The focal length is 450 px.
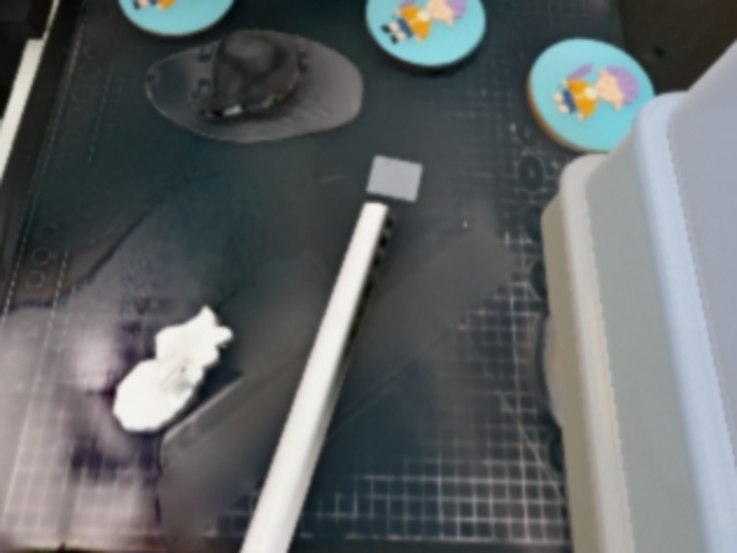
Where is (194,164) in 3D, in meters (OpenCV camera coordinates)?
(-0.129, -0.085, 0.326)

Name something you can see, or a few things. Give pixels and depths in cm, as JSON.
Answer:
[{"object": "cutting mat", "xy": [427, 362], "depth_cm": 30.6}]

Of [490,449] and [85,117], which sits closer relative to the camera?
[490,449]

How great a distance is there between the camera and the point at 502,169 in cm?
33.4

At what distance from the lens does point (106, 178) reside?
322 millimetres

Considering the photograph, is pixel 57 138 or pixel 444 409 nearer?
pixel 444 409

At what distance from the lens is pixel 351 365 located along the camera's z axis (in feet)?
0.997

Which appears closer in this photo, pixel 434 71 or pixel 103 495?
pixel 103 495

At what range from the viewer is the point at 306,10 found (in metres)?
0.355

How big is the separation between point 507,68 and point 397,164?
126 mm

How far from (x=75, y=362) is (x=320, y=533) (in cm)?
18.6

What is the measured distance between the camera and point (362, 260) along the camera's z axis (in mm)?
292

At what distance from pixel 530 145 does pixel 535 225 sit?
6.4 centimetres

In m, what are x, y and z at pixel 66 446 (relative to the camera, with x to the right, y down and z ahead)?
(-0.184, 0.101, 0.289)

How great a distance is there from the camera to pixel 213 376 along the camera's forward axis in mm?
300

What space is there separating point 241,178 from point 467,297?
183 mm

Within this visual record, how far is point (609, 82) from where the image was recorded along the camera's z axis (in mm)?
338

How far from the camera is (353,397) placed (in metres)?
0.300
